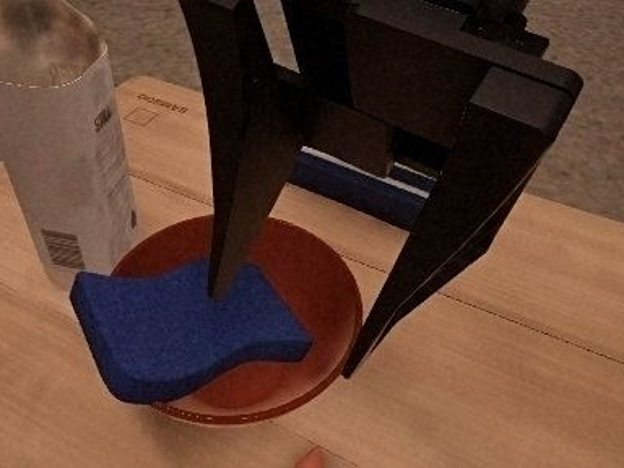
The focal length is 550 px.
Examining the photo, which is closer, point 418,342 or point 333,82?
point 333,82

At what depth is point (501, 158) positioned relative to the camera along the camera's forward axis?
0.139 m

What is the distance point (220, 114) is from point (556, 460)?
0.278 m

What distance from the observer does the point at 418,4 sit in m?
0.141

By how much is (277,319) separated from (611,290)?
267mm

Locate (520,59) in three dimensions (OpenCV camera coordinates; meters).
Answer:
(0.048, -0.041, 0.131)

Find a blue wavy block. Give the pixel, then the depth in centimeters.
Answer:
[179, 324], 27.5 centimeters

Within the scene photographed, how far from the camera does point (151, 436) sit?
0.310 m

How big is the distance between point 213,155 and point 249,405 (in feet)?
0.588

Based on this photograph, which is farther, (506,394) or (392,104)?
(506,394)

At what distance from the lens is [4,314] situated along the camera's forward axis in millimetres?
360

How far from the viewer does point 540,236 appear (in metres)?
0.463

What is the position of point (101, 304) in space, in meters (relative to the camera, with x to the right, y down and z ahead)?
(-0.102, 0.034, 0.260)

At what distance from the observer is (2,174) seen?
18.26 inches

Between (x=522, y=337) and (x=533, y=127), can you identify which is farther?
(x=522, y=337)

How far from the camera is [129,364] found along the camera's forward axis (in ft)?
0.783

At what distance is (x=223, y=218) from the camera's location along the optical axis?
0.200 metres

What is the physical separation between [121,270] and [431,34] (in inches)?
9.03
